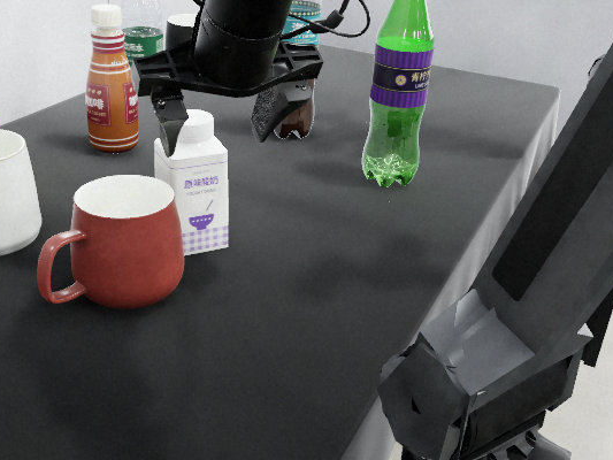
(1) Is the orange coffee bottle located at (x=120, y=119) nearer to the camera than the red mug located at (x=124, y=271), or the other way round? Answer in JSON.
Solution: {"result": "red mug"}
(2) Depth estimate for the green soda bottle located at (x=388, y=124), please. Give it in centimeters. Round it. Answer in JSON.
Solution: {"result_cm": 81}
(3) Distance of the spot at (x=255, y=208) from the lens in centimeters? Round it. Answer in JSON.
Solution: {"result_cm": 78}
